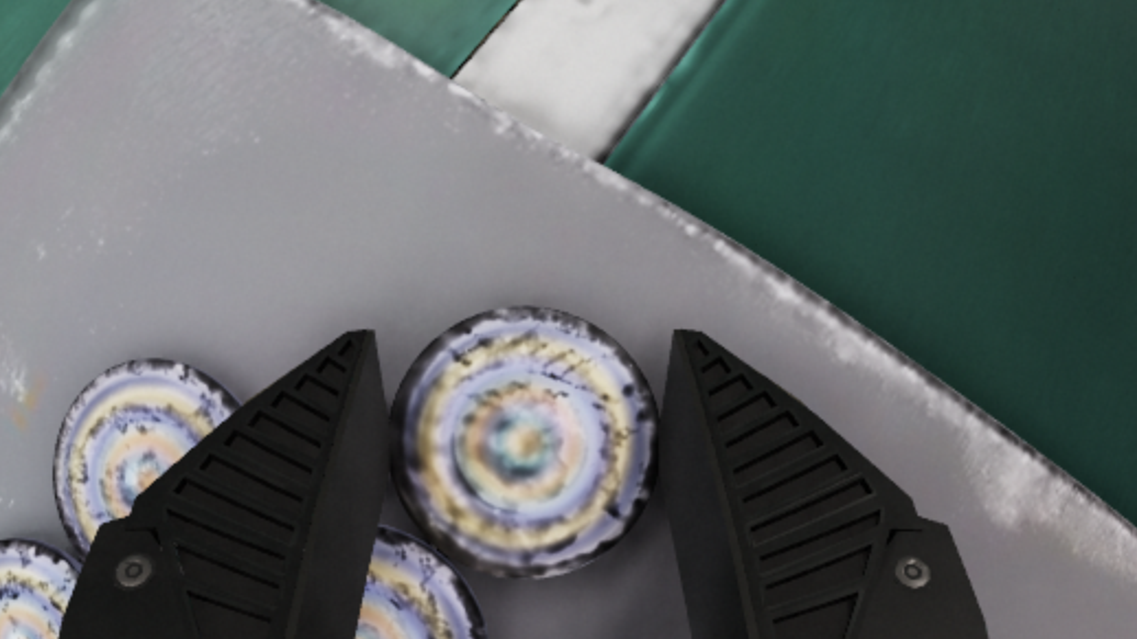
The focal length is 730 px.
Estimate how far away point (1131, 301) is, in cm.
14.7
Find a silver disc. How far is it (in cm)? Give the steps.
Location: (508, 409)
Edge pixels: (524, 305), (524, 579)
Size in the image = 579 - 305 = 274 px
Real size ~ 4.7 cm
Depth = focal length * real size / size in the image = 730 * 4.7 / 274 = 12.5 cm
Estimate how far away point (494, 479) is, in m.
0.119
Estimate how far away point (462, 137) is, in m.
0.139
